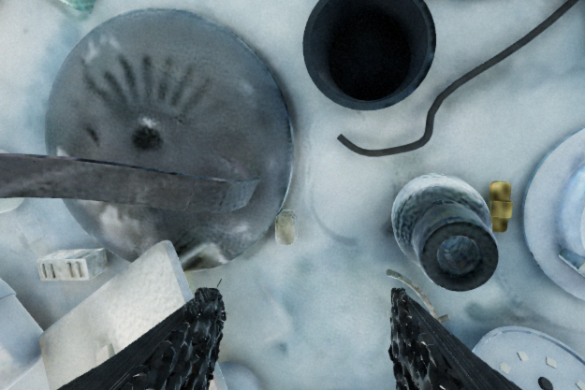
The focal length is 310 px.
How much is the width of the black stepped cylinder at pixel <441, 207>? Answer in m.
Close to 0.045 m.
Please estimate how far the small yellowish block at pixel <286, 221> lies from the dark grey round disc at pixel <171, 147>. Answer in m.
Straight line: 0.061 m.
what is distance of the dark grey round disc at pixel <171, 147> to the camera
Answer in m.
That's 0.139 m.
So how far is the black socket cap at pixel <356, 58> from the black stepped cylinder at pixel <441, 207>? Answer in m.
My estimate is 0.065 m.
